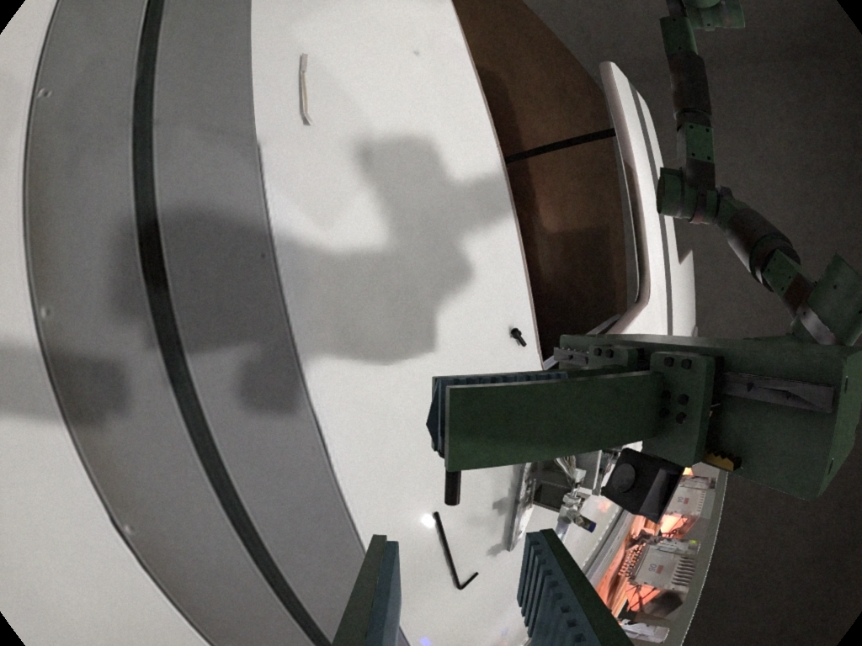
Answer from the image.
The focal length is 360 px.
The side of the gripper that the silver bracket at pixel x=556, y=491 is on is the right.
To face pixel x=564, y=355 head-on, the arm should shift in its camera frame up.
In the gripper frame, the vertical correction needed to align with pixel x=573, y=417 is 3.5 cm up.
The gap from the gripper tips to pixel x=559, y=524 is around 31.1 cm.
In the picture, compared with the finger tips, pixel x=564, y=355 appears higher.
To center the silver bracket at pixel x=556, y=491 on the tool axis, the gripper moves 12.8 cm right and 12.1 cm down.
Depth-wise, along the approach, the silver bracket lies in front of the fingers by 26.7 cm.
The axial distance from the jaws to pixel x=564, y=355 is 11.2 cm.
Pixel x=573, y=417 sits 10.0 cm from the camera.
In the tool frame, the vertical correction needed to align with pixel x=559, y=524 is 14.9 cm down.
